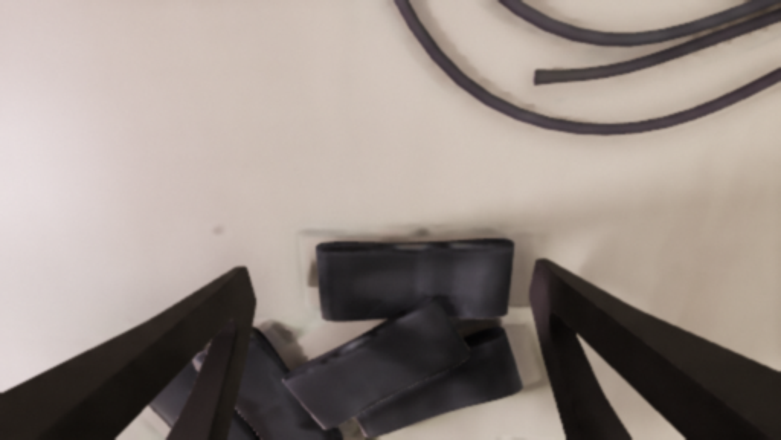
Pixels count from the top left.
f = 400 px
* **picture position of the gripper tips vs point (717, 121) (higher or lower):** lower
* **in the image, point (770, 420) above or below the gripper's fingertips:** below
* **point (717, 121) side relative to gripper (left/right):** right
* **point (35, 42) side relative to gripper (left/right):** left
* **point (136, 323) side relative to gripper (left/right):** left
